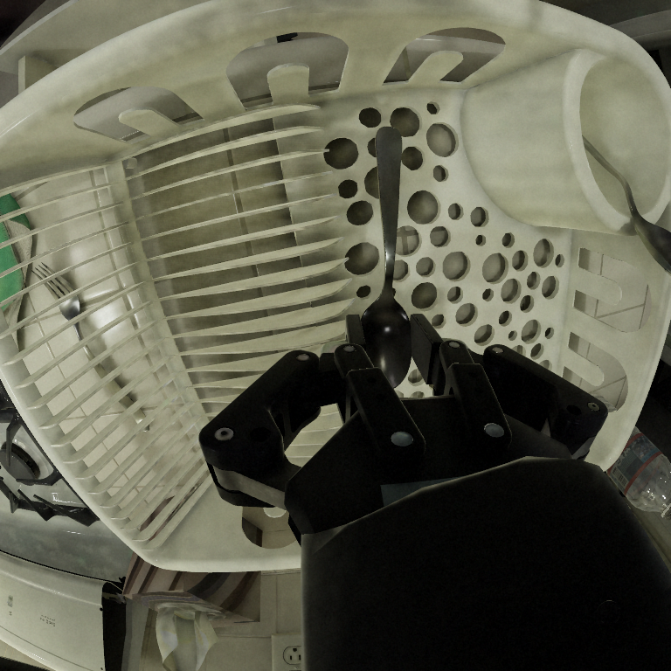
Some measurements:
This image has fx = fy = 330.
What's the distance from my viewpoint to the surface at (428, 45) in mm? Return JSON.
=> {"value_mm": 164}
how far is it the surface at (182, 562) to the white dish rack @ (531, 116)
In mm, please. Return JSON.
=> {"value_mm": 387}
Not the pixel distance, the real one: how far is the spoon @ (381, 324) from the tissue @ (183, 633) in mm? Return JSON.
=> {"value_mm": 369}
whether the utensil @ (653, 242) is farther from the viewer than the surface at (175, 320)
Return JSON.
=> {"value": false}
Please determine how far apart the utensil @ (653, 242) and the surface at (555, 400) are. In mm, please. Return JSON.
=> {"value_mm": 128}
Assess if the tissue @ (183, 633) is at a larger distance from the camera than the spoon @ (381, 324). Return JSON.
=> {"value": true}
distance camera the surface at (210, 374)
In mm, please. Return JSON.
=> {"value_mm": 259}
